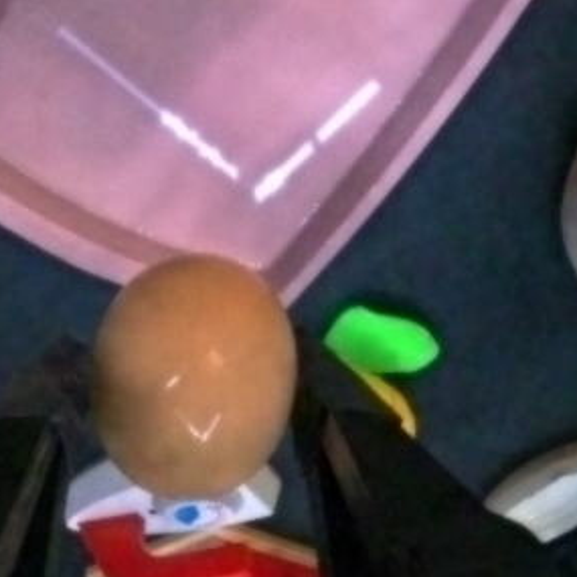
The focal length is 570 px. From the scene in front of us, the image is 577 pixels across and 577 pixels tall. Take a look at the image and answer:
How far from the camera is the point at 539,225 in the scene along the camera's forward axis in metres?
0.23

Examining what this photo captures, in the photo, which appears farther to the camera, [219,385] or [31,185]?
[31,185]

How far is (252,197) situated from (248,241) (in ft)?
0.06

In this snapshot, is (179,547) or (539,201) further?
(179,547)

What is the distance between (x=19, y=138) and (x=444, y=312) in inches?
7.51

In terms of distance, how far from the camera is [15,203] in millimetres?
173

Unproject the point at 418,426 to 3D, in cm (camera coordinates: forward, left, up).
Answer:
(30.9, -7.4, -7.7)

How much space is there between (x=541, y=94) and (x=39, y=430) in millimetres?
194

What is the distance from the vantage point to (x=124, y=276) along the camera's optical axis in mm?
199

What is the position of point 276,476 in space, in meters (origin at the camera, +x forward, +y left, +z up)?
(0.314, 0.004, -0.108)

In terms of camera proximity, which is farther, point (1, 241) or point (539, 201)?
point (539, 201)

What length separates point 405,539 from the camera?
7.4 centimetres

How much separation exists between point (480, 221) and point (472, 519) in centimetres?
16.3

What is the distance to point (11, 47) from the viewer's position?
14.8 centimetres

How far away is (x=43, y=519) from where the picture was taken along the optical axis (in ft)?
0.32

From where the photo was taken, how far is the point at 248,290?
0.325ft

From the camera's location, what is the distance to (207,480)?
0.10 m
